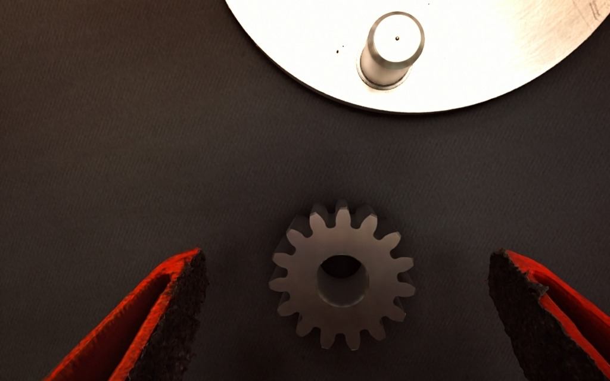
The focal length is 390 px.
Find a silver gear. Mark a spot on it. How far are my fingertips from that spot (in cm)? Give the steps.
Where the fingertips would meet: at (344, 273), depth ≈ 9.9 cm
Silver gear: at (330, 237), depth ≈ 11.1 cm
Forward = object depth - fingertip depth = 11.1 - 9.9 = 1.2 cm
Right of the fingertips ≈ -0.3 cm
Down from the fingertips ≈ -0.8 cm
Straight-line distance = √(forward² + right² + down²) = √(1.2² + (-0.3)² + (-0.8)²) = 1.5 cm
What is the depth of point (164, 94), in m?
0.136
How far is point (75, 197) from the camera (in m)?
0.142
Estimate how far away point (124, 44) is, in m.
0.135
